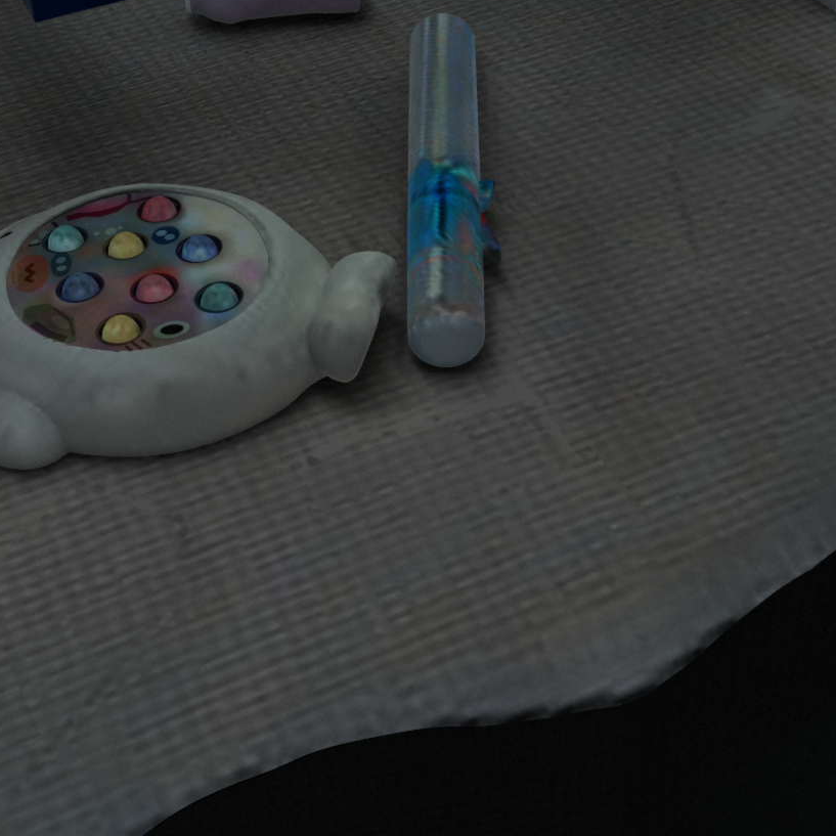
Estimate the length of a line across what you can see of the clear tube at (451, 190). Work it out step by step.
Actual span ≈ 5.0 cm
Opposite edges: (408, 190), (495, 190)
Span in pixels = 495 - 408 = 87 px
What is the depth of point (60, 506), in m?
0.916
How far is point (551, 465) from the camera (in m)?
0.922
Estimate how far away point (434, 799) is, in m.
0.852
